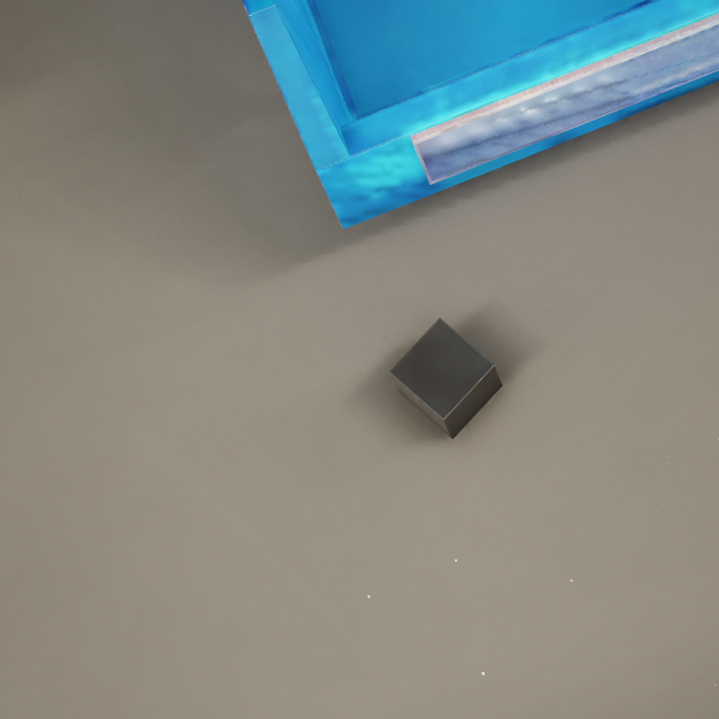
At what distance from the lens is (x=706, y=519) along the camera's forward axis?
1357mm

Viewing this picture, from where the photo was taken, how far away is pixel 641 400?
1377 mm

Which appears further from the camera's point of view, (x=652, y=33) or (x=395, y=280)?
(x=395, y=280)

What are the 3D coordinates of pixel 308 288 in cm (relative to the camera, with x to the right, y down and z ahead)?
(-2.4, -3.4, 141.6)

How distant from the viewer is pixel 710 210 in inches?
54.99

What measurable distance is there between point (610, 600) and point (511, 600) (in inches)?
1.78

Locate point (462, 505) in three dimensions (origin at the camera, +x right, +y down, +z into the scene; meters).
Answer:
(0.048, 0.068, 1.376)

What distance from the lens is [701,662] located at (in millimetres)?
1339

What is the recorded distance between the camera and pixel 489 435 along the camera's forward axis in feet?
4.537

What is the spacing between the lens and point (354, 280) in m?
1.414

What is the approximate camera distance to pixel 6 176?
145.5 cm

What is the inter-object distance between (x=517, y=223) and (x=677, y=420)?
123 millimetres

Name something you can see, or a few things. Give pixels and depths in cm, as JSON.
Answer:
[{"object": "black cube", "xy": [438, 376], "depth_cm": 135.8}]

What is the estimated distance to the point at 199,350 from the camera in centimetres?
141.6

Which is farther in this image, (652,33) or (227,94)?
(227,94)

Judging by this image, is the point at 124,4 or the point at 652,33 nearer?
the point at 652,33

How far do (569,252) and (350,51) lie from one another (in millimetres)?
141

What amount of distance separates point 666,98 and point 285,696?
32.3 cm
